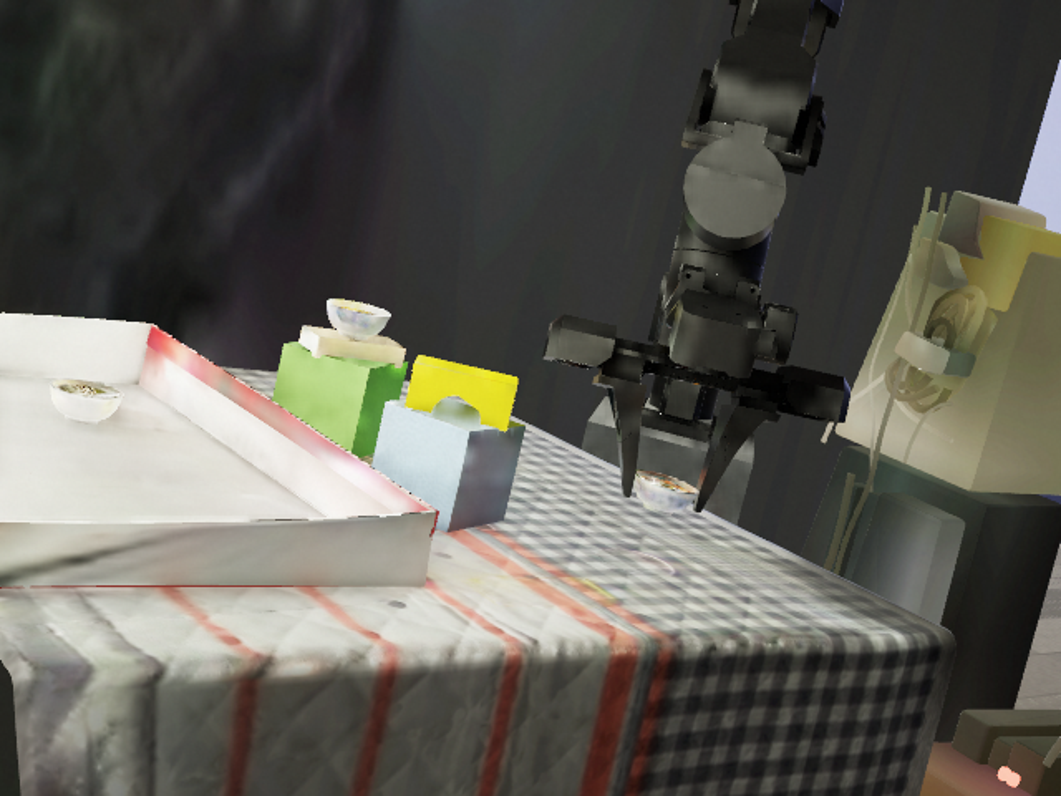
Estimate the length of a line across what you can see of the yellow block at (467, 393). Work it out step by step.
Real size: about 5.9 cm
Opposite edges: (409, 380), (512, 404)
Apparent size = sqrt((512 - 409)^2 + (404 - 380)^2) = 106 px
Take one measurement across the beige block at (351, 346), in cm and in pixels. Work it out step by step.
Real size: about 6.6 cm
Opposite edges: (300, 340), (404, 354)
Apparent size = sqrt((404 - 300)^2 + (354 - 340)^2) = 105 px
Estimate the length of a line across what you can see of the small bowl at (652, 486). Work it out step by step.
Real size: about 3.7 cm
Opposite edges: (633, 484), (690, 503)
Apparent size = sqrt((690 - 633)^2 + (503 - 484)^2) = 60 px
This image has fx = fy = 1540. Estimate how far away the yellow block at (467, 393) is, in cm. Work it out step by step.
Distance = focal length * real size / apparent size = 1540 * 5.9 / 106 = 85.7 cm
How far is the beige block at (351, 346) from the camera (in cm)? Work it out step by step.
Distance = focal length * real size / apparent size = 1540 * 6.6 / 105 = 96.8 cm
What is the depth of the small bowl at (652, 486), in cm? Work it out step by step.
Distance = focal length * real size / apparent size = 1540 * 3.7 / 60 = 95.0 cm
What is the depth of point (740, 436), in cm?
94.1
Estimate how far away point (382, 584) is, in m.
0.732
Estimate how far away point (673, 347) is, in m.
0.884
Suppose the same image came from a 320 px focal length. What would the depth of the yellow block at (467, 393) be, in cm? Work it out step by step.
Distance = focal length * real size / apparent size = 320 * 5.9 / 106 = 17.8 cm
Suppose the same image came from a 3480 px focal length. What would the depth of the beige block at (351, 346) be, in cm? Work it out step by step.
Distance = focal length * real size / apparent size = 3480 * 6.6 / 105 = 218.7 cm
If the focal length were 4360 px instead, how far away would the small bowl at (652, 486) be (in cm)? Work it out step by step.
Distance = focal length * real size / apparent size = 4360 * 3.7 / 60 = 268.9 cm
